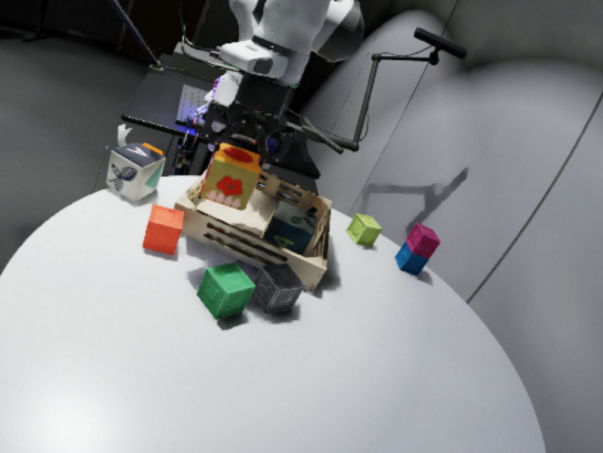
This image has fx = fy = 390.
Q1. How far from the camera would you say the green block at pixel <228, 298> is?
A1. 526 mm

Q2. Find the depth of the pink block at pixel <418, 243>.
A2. 884 mm

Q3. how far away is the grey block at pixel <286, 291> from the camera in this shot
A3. 589 mm

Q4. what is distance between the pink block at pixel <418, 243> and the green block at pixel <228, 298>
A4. 519 mm

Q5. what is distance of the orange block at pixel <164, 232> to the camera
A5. 583 mm

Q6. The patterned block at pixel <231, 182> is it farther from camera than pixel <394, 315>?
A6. no

